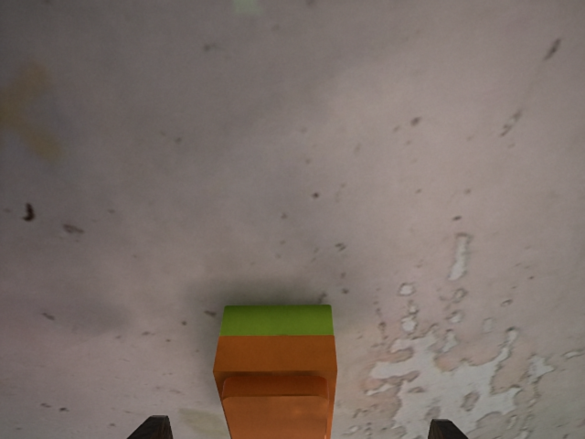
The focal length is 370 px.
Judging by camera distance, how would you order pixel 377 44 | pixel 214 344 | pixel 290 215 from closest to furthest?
pixel 377 44 < pixel 290 215 < pixel 214 344

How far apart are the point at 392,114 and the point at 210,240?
0.050 metres

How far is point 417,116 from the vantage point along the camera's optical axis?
7.1 centimetres

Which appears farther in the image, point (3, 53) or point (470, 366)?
point (470, 366)

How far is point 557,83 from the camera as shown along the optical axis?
0.067 metres

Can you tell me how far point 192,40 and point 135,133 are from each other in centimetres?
2.2

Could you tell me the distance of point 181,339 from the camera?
0.115 metres

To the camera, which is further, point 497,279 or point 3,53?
point 497,279

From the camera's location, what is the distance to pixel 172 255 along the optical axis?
9.3 centimetres

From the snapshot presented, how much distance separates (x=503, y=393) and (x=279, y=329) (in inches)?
3.73

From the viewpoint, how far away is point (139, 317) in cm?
10.8

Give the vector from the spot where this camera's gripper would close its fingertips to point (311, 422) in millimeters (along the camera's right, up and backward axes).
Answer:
(3, 3, 0)

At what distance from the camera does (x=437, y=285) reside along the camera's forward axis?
0.100 m

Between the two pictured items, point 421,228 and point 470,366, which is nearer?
point 421,228

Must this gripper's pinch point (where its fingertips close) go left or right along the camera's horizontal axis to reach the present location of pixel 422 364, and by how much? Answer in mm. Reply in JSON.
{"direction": "right", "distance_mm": 42}

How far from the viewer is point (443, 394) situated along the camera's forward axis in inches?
5.30

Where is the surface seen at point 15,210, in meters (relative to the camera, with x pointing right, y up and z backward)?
(-0.064, 0.002, -0.085)

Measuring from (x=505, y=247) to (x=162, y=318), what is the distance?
0.096 metres

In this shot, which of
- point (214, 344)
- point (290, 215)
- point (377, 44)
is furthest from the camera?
point (214, 344)

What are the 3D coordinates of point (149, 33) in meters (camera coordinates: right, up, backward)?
(-0.024, 0.032, -0.062)

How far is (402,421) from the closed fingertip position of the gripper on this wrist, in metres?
0.073

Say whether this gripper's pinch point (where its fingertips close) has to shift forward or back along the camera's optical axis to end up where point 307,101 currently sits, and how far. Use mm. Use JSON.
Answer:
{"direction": "back", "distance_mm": 25}

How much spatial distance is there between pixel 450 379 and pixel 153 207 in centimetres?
11.4

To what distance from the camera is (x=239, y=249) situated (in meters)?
0.092

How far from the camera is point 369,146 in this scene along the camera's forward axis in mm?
75

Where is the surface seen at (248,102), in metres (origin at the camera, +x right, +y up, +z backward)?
(-0.008, 0.022, -0.069)

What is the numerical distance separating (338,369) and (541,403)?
0.082 metres
